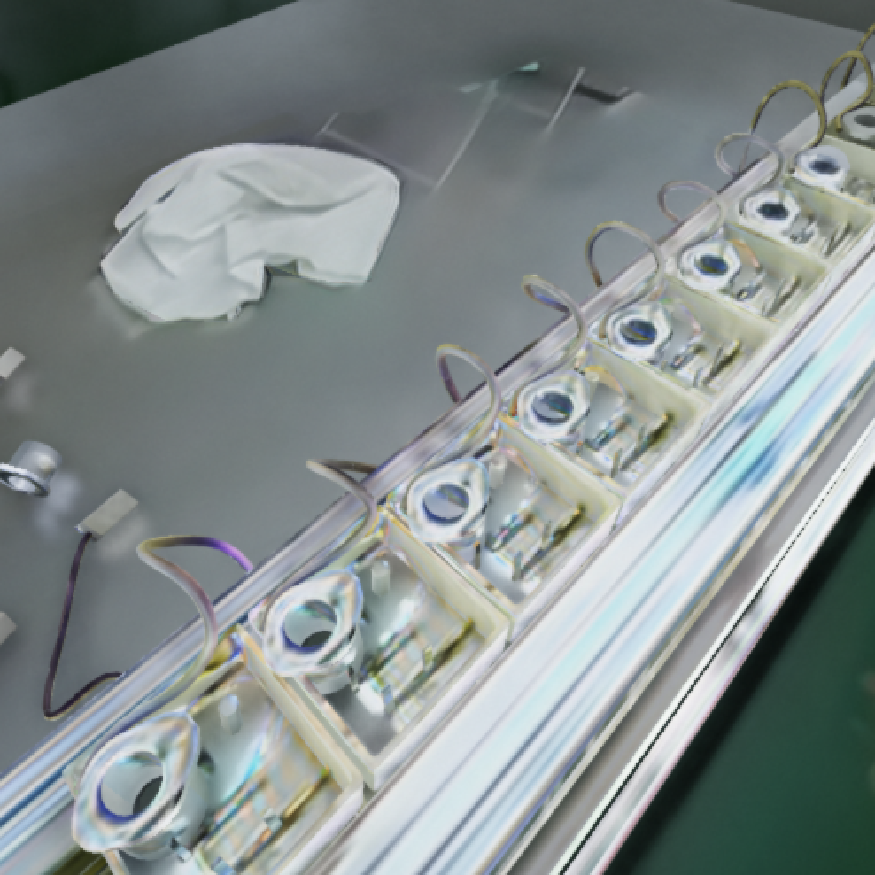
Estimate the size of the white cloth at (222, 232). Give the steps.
True span ≈ 20.2 cm
Edges: (119, 232), (385, 232)
Span in pixels = 385 - 119 = 266 px
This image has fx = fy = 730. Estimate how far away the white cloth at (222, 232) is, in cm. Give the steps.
Distance = focal length * true span / span in pixels = 730 * 20.2 / 266 = 55.4 cm
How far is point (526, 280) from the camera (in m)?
0.26
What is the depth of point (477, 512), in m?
0.21
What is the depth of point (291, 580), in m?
0.20
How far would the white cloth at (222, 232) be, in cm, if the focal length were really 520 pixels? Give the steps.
Distance = focal length * true span / span in pixels = 520 * 20.2 / 266 = 39.5 cm
